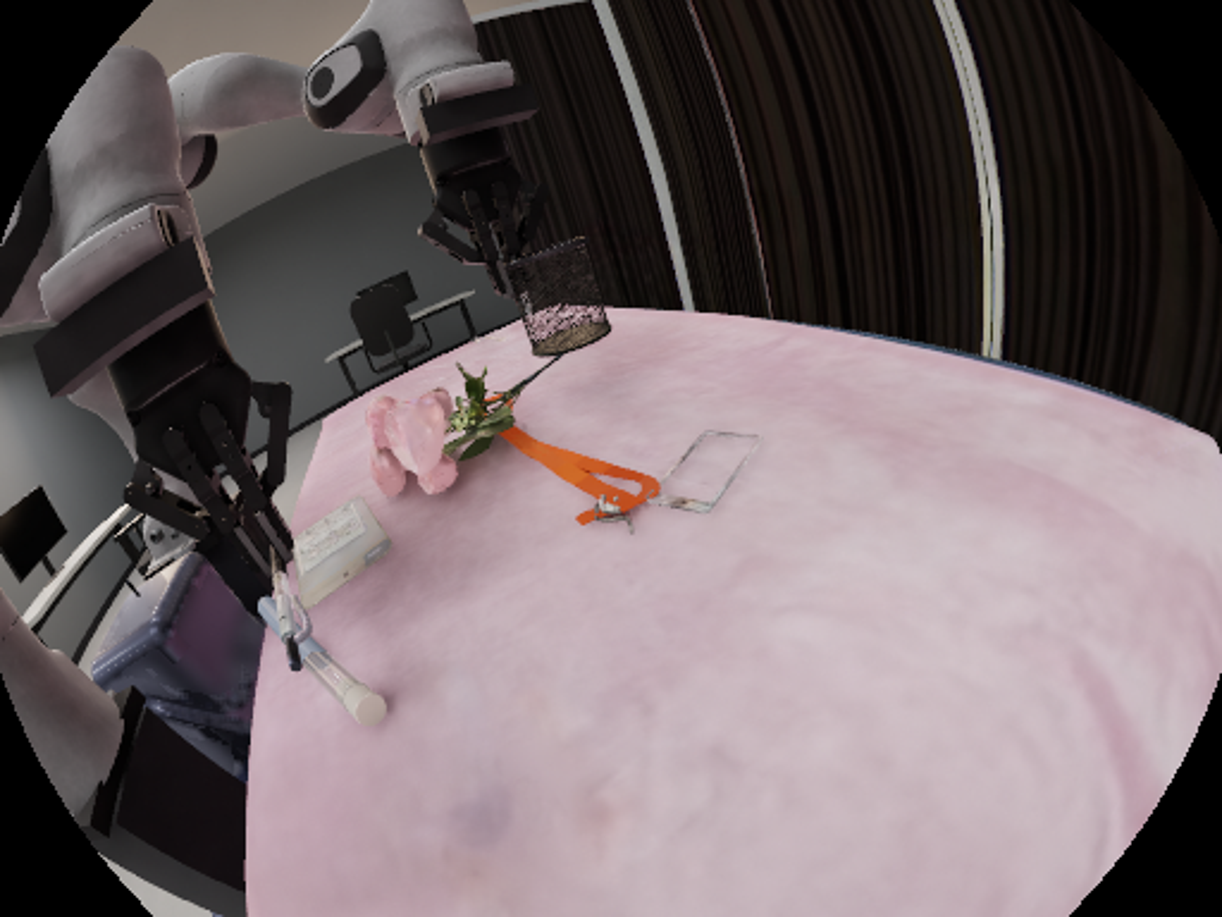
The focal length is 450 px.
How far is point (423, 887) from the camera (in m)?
0.11
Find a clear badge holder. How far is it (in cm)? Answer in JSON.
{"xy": [707, 476], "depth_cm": 30.8}
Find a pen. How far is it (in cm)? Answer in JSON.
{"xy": [282, 579], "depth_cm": 19.2}
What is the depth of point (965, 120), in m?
0.36
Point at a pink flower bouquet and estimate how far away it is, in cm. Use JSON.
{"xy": [404, 440], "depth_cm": 35.6}
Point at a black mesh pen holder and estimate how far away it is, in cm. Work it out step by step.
Location: (605, 330)
Opposite edges: (520, 312), (597, 286)
Apparent size = √((597 − 520)² + (312 − 286)²) = 81 px
Real size ≈ 7.5 cm
Distance = focal length × real size ÷ apparent size = 450 × 7.5 ÷ 81 = 41.7 cm
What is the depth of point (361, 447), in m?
0.63
